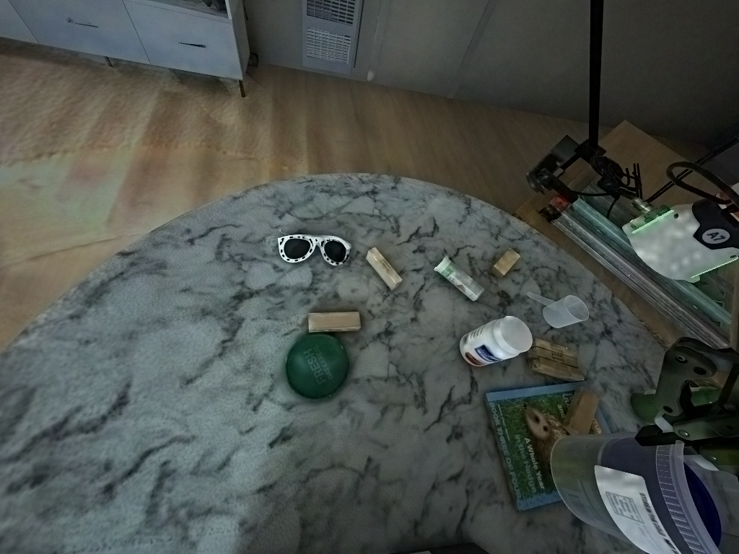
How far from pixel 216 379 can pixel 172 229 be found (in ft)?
0.803

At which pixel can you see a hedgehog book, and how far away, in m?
(543, 412), 0.368 m

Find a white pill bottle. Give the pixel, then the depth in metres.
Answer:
(472, 344), 0.363 metres

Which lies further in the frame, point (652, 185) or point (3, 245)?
point (3, 245)

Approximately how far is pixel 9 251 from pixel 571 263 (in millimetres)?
1929

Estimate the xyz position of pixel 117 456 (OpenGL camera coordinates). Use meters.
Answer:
(-0.259, -0.184, -0.255)

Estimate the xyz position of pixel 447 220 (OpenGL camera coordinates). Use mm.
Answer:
(168, 122, -534)

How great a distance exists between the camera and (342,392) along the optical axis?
33.0 centimetres

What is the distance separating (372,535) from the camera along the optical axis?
0.269 meters

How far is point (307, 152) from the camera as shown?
1.650 meters

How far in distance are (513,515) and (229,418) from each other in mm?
364

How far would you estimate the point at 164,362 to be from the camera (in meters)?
0.302

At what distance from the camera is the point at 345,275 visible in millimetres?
415

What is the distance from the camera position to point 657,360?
1.562 feet

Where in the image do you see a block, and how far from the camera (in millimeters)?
(579, 425), 353 millimeters

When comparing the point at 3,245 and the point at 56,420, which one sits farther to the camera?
the point at 3,245

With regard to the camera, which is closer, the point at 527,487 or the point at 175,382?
the point at 175,382

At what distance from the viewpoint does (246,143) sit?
156.4 centimetres

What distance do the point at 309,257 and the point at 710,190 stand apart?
1610 millimetres

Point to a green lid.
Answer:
(315,371)

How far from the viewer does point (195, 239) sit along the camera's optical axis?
0.386 metres
